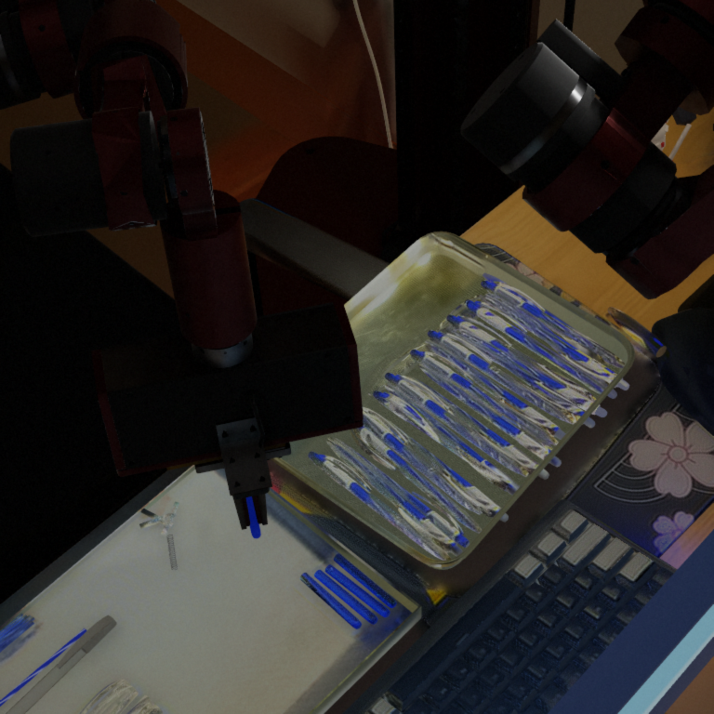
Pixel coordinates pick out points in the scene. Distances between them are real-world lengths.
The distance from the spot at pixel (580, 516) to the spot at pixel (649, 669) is 44.0 centimetres.
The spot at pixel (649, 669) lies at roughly 58.7 centimetres from the camera.
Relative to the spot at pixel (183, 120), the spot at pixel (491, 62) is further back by 73.5 centimetres.
